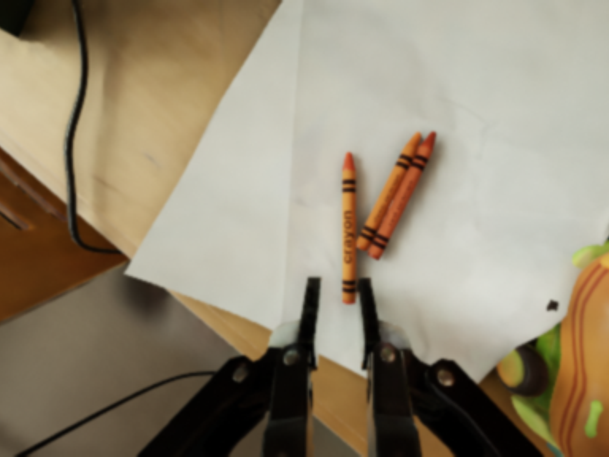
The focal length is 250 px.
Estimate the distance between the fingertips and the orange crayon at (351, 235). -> 0.032m
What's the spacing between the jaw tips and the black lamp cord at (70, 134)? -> 0.180m
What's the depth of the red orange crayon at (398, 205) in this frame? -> 0.142m
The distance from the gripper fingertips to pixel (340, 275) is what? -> 0.021m
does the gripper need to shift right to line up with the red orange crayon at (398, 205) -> Yes
